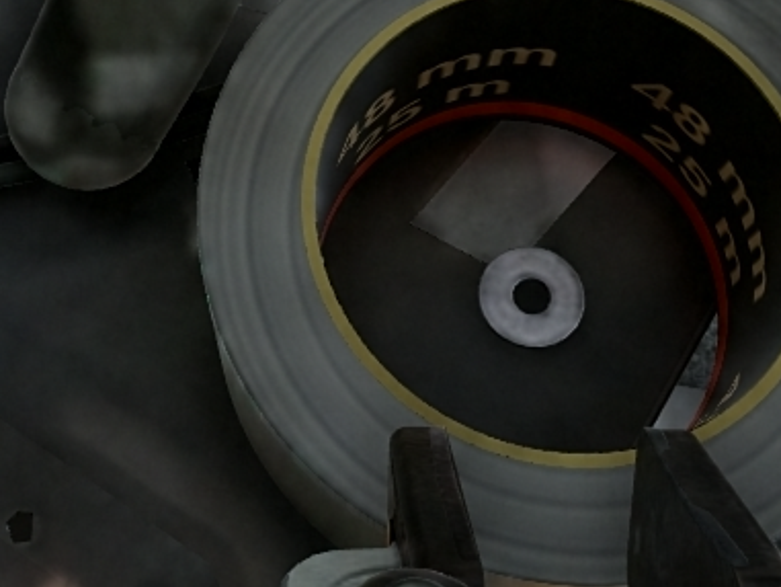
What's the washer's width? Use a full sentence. The real width of the washer is roughly 2.0 cm.
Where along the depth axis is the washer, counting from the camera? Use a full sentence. The washer lies at roughly 25.5 cm from the camera.
